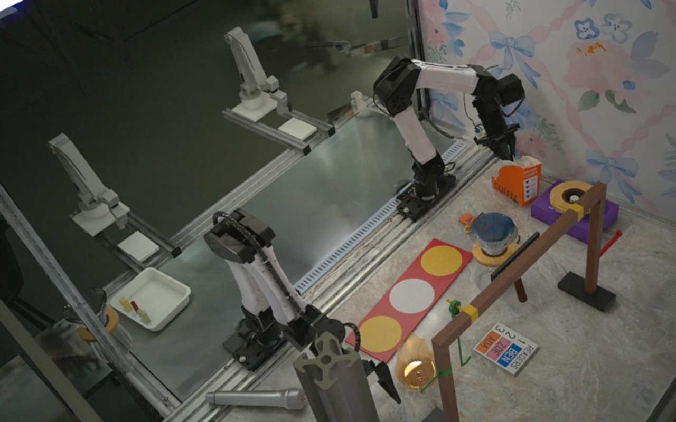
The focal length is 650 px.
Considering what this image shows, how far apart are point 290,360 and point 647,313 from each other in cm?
82.3

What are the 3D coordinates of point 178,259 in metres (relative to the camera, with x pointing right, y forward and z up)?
(-0.464, 1.900, -0.141)

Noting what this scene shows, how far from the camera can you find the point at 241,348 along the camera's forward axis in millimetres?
1586

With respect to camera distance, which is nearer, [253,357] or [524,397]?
[524,397]

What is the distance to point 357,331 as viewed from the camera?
127.5 centimetres

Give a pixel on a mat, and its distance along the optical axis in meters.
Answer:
(398, 304), 1.613 meters

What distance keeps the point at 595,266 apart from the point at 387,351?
1.648 feet

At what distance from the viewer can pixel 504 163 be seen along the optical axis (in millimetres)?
1769

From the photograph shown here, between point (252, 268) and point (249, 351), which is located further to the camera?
point (249, 351)

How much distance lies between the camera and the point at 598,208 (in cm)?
132.4

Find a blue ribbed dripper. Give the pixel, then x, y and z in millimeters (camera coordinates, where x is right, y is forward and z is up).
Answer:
(491, 236), at (361, 1531, -59)

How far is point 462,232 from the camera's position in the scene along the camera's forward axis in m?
1.755

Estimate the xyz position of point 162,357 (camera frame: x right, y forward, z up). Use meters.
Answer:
(-0.442, 1.642, -0.369)

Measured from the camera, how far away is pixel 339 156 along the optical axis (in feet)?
6.915

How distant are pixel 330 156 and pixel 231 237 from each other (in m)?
0.878

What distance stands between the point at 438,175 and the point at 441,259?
0.244 metres

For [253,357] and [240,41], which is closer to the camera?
[253,357]

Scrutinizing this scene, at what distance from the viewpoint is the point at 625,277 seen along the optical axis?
5.067 feet

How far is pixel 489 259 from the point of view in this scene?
150.6 cm
